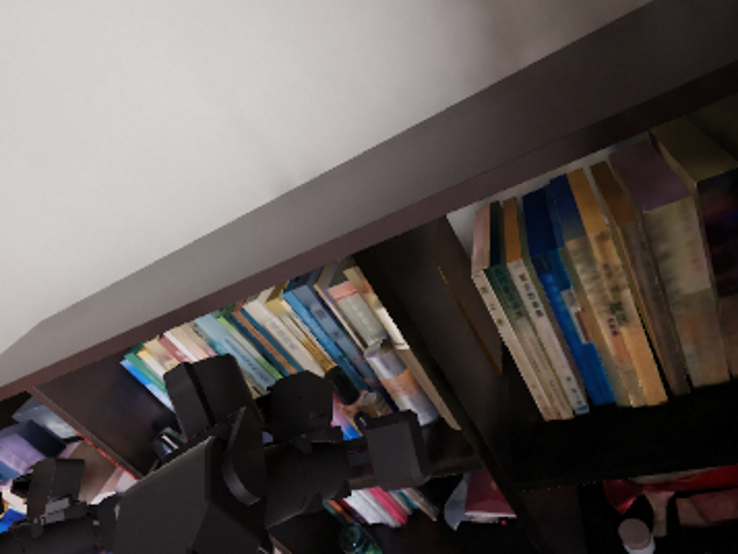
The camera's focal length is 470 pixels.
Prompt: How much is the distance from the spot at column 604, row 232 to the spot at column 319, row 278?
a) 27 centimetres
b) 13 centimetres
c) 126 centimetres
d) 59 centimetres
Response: a

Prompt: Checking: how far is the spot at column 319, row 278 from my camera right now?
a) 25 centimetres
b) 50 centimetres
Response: b

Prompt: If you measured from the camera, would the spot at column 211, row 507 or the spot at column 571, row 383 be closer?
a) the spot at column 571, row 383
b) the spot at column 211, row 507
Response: b

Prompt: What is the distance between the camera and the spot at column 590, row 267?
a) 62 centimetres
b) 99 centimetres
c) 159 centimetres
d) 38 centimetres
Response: d

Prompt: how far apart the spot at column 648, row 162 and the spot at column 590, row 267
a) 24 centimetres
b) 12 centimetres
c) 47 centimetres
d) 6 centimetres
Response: b

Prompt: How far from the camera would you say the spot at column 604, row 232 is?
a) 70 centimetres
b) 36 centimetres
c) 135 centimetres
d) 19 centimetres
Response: b

